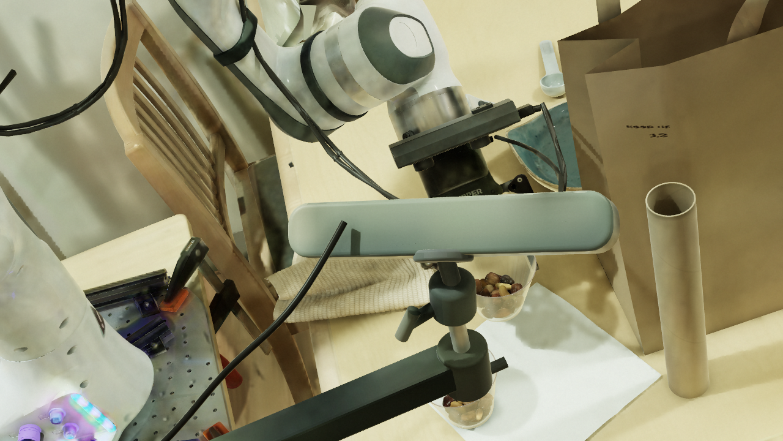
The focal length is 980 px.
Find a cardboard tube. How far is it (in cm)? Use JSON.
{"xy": [679, 343], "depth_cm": 97.6}
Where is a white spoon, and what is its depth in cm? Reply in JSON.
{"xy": [555, 84], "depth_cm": 145.3}
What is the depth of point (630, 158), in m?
0.94
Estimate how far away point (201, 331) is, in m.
1.27
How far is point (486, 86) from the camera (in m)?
1.50
